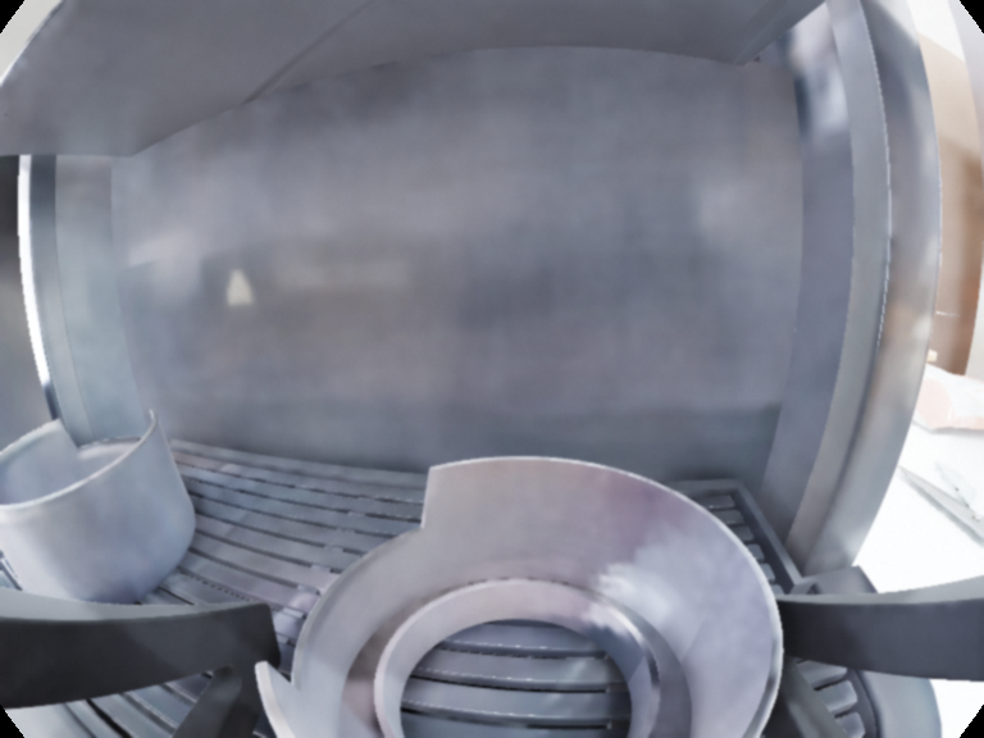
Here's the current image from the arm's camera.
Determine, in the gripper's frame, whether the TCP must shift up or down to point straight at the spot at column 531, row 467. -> For pointing at the spot at column 531, row 467, the required vertical shift in the tool frame is up.
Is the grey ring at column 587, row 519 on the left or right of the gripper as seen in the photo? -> Looks like right.
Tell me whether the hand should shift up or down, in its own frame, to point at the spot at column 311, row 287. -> In the tool frame, the vertical direction toward the spot at column 311, row 287 is up.
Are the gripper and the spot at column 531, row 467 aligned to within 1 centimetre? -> no
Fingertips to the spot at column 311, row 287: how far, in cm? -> That's about 12 centimetres.
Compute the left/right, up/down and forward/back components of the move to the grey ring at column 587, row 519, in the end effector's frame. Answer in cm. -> The hand-frame displacement from the fingertips to the grey ring at column 587, row 519 is 2 centimetres right, 2 centimetres up and 2 centimetres forward.
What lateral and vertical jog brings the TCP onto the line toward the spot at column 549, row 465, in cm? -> That's 1 centimetre to the right and 3 centimetres up.
